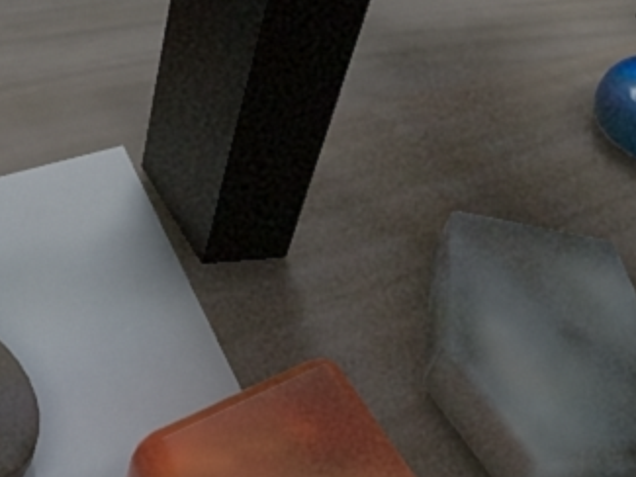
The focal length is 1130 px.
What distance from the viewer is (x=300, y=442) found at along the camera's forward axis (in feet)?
1.04

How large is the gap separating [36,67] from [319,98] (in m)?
0.16

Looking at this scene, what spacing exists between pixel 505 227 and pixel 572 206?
7.7cm

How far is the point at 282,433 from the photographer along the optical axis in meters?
0.32

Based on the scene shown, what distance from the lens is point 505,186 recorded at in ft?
1.69

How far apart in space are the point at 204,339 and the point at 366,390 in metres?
0.06

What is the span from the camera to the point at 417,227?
0.48 metres

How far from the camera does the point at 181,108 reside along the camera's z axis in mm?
411

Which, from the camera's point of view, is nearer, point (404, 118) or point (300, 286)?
point (300, 286)

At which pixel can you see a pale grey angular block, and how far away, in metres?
[541, 329], 0.417 metres

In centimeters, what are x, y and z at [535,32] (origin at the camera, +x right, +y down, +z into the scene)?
(11.3, -10.9, 61.5)

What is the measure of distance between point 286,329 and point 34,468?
0.366 feet

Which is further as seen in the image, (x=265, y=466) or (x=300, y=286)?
(x=300, y=286)

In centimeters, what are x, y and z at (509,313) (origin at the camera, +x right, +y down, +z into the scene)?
(6.8, 2.7, 41.8)

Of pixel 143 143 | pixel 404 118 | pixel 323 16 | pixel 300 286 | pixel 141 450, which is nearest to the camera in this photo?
pixel 141 450

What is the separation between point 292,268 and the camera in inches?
17.31

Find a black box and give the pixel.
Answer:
[220, 169]

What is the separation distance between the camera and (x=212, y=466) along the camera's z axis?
0.30 m

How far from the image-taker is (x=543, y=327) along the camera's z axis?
0.42 m
